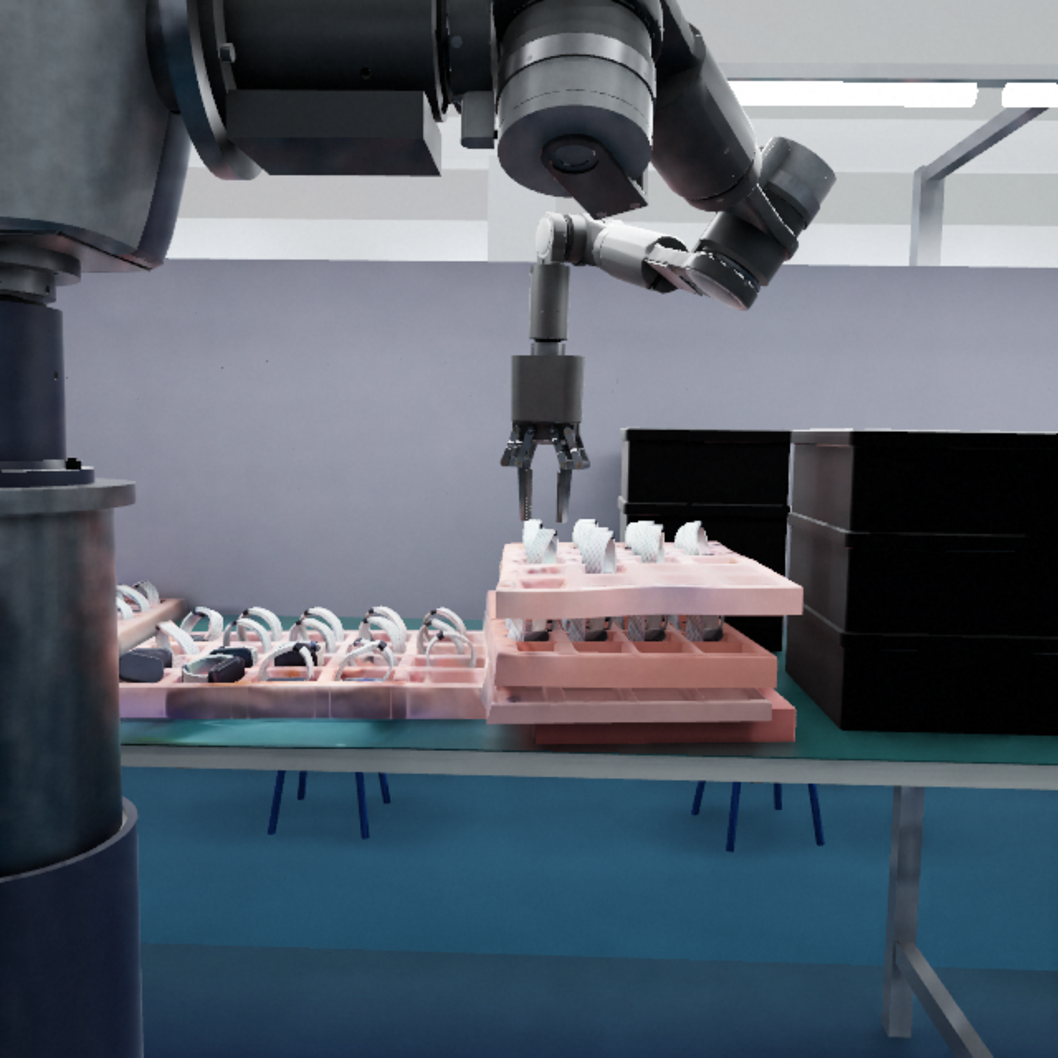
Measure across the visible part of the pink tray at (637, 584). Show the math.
Actual size ≈ 30.9 cm
Edge pixels: (499, 581), (789, 581)
Apparent size = 789 - 499 = 290 px
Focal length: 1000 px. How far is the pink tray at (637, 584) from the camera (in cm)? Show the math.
Distance = focal length * actual size / apparent size = 1000 * 30.9 / 290 = 106.6 cm
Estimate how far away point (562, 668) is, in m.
1.02
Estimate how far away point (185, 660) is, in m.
1.26
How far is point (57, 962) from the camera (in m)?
0.63
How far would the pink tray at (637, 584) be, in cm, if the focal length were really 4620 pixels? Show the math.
Distance = focal length * actual size / apparent size = 4620 * 30.9 / 290 = 492.3 cm
